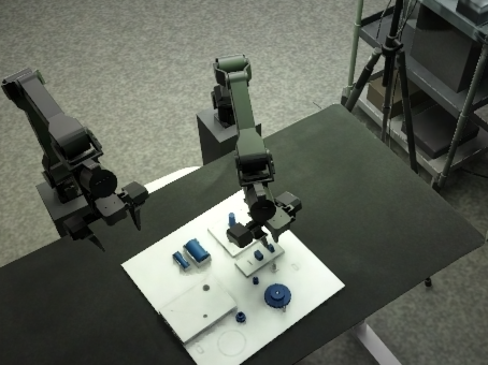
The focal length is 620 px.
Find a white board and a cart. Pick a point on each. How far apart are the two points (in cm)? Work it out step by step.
White board: pixel (231, 268), depth: about 149.1 cm
Cart: pixel (455, 104), depth: about 237.0 cm
Gap in the image plane: about 99.0 cm
Depth gap = 237.0 - 149.1 = 87.9 cm
Straight-line distance = sqrt(gap in the image plane^2 + depth gap^2) = sqrt(99.0^2 + 87.9^2) = 132.4 cm
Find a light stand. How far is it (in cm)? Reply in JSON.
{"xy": [395, 44], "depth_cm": 181.4}
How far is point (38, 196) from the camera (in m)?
2.759
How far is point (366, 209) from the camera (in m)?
1.592
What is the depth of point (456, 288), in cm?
240.1
